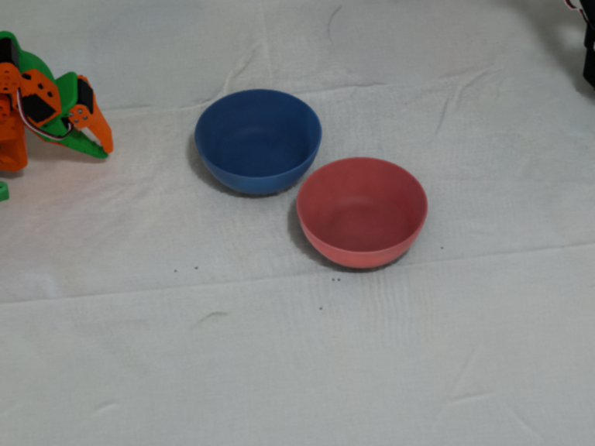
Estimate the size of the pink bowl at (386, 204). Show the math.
Real size ~ 12.5 cm
Edges: (296, 212), (426, 212)
Size in the image = 426 - 296 = 130 px
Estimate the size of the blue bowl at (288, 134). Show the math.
Real size ~ 12.6 cm
Edges: (195, 141), (320, 141)
Size in the image = 320 - 195 = 125 px
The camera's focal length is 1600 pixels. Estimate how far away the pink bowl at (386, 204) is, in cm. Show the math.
Distance = focal length * real size / size in the image = 1600 * 12.5 / 130 = 153.8 cm
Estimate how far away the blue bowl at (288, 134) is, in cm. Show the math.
Distance = focal length * real size / size in the image = 1600 * 12.6 / 125 = 161.3 cm
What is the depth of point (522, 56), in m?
1.744
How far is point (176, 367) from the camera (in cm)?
146.7
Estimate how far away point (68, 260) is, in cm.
155.5
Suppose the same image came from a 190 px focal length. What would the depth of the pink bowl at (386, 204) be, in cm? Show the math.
Distance = focal length * real size / size in the image = 190 * 12.5 / 130 = 18.3 cm
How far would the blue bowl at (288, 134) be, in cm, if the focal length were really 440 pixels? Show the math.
Distance = focal length * real size / size in the image = 440 * 12.6 / 125 = 44.4 cm
